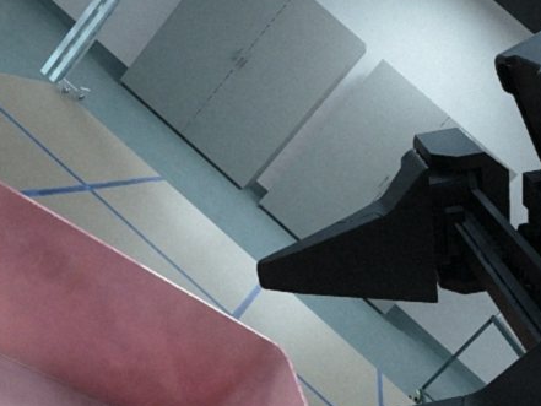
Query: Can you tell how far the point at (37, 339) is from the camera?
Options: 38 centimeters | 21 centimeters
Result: 38 centimeters
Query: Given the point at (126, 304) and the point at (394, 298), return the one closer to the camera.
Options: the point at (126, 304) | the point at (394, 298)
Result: the point at (394, 298)
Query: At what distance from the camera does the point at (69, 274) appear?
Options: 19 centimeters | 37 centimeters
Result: 37 centimeters
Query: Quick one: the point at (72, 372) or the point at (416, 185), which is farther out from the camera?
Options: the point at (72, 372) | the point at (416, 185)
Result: the point at (72, 372)
